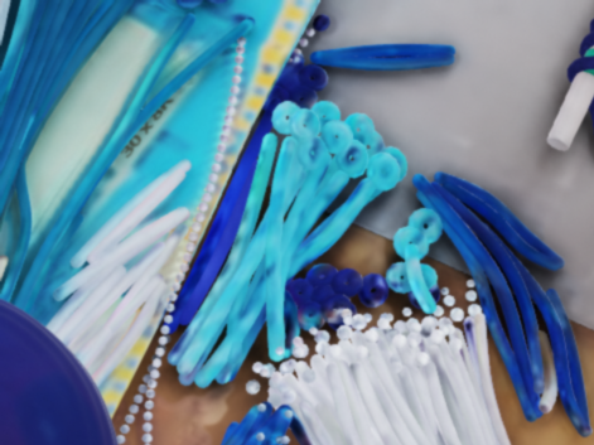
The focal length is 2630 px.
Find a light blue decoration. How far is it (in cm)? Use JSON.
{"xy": [411, 284], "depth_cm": 120.8}
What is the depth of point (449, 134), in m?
1.245
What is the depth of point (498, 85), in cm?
125.1
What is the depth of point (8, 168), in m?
1.203
